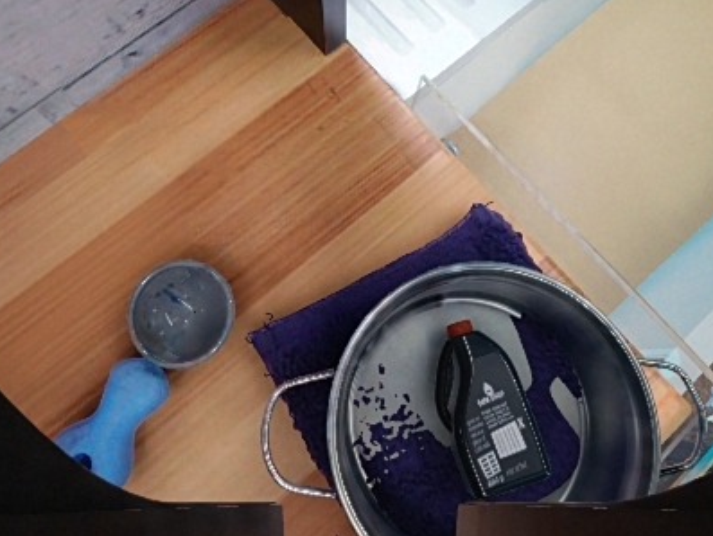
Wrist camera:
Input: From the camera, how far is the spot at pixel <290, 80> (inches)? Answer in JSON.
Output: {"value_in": 8.0}
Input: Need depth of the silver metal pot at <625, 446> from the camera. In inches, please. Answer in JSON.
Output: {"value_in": 6.1}
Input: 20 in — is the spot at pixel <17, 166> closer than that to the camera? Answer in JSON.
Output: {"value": true}
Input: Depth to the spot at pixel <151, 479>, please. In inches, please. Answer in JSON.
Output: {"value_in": 6.8}
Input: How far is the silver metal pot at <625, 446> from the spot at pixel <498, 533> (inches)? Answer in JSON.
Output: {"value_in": 4.0}
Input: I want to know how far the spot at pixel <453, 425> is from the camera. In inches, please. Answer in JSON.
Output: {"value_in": 6.2}
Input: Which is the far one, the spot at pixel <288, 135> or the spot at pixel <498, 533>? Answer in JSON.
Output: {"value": "spot at pixel <288, 135>"}
